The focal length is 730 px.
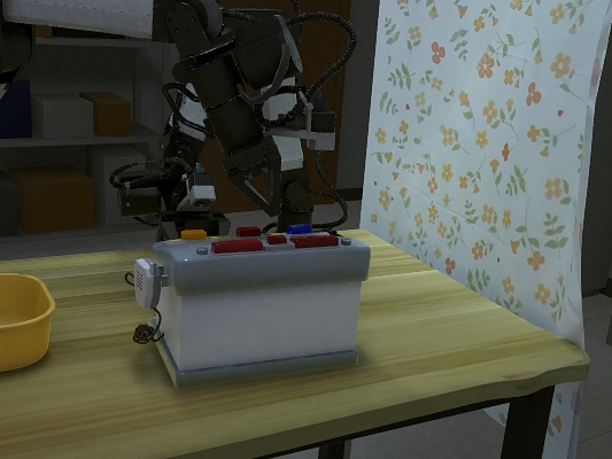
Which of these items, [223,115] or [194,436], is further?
[223,115]

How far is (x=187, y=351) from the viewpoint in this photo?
2.664 feet

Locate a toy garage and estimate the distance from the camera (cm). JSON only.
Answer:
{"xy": [204, 297], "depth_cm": 80.0}

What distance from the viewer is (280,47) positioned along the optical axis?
0.82m

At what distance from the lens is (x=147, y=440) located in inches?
28.32

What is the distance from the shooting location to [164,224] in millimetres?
1110

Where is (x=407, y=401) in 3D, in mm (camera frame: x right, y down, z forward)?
(114, 193, 825)

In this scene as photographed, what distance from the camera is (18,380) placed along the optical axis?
2.660 feet

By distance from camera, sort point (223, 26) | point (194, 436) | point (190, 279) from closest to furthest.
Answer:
point (194, 436) → point (190, 279) → point (223, 26)

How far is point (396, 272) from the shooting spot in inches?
48.29

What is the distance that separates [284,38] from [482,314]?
0.51m

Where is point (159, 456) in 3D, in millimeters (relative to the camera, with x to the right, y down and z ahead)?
(-139, 215, 696)

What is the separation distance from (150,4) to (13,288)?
0.40 meters

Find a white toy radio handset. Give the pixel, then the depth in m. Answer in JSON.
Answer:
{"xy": [149, 281], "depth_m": 0.797}

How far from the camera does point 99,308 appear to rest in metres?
1.01

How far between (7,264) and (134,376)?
0.42 m

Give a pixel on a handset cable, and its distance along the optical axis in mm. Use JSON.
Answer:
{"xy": [147, 333], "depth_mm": 866}

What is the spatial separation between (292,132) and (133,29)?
0.21 metres

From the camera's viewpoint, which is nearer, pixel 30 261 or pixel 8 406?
pixel 8 406

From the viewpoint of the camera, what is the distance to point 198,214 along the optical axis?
1147 mm
